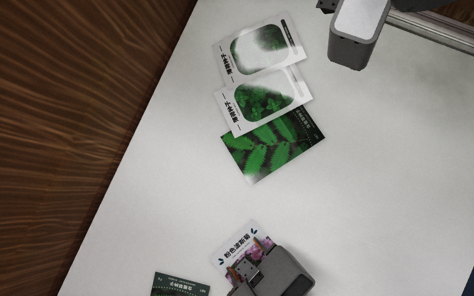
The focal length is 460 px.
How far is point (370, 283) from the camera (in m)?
0.85
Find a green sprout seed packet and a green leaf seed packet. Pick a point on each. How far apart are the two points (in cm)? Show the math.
Green sprout seed packet: pixel (263, 51), depth: about 92.9 cm
Green leaf seed packet: pixel (301, 134), depth: about 90.0 cm
Difference in the image plane: about 18.6 cm
Depth difference = 92.9 - 90.0 = 2.9 cm
Straight-line distance = sqrt(difference in the image plane^2 + depth difference^2) = sqrt(18.6^2 + 2.9^2) = 18.8 cm
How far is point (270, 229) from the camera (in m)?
0.89
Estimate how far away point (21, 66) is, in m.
0.58
